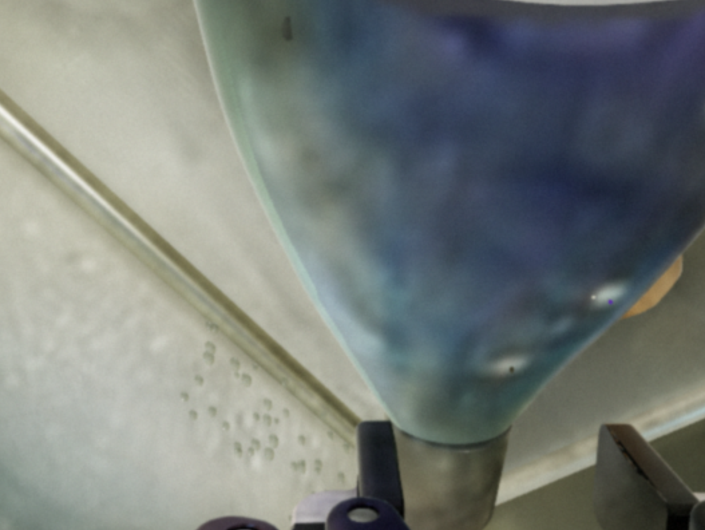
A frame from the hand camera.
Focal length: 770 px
- how far is the spot at pixel (357, 420) from the spot at pixel (482, 224) in real life
(Unit: millimeters)
- Approximately 138 millimeters
- how far away is the spot at pixel (194, 474) from the spot at pixel (3, 147)
(Unit: millimeters)
- Approximately 93 millimeters
- Could you estimate how far the spot at pixel (194, 474) is from the camera, in millimeters?
- Approximately 186 millimeters
- How much distance separates the camera from the spot at pixel (3, 147), in millimeters?
- Approximately 190 millimeters
